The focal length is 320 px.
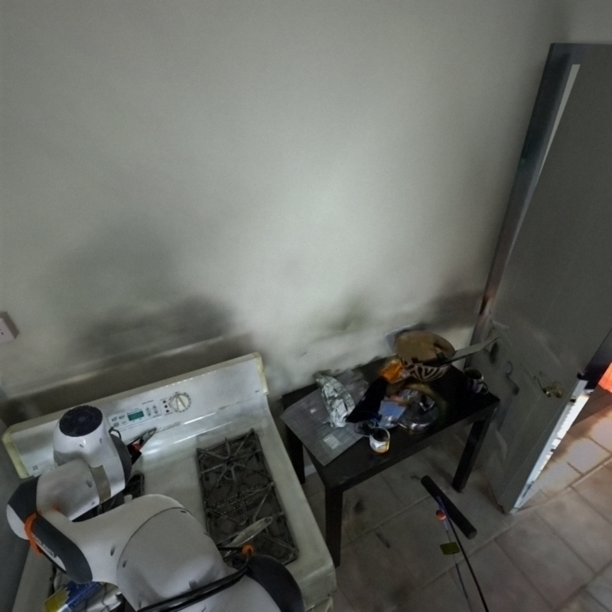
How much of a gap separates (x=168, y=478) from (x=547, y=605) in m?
1.736

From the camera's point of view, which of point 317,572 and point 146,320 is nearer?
point 317,572

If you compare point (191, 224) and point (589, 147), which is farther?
point (589, 147)

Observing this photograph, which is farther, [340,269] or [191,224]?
[340,269]

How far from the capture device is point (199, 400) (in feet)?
3.581

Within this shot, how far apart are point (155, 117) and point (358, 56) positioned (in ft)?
2.166

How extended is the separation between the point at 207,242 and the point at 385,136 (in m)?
0.758

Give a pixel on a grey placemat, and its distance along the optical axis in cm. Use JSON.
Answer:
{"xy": [314, 410], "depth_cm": 147.4}

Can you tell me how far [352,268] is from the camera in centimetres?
141.2

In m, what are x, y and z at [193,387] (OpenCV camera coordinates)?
(-0.376, 0.271, 1.076)

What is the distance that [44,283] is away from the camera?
957 millimetres

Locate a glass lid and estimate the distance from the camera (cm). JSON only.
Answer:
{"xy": [423, 415], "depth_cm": 139.6}

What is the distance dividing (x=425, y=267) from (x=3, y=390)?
1734mm

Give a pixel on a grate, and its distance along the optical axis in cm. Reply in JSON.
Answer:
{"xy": [208, 509], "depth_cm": 93.5}

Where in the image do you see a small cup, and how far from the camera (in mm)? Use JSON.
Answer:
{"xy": [381, 436], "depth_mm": 1321}

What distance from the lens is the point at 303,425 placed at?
4.626ft

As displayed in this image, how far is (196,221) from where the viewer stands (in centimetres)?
105.4

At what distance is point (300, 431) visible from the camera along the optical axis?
138.4 cm

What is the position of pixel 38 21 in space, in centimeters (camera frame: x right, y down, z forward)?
(-59.9, -63.7, 72.2)

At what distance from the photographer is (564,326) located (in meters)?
1.307

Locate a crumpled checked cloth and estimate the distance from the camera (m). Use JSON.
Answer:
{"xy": [335, 390], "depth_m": 1.465}

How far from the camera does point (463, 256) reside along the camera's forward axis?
167.8 cm
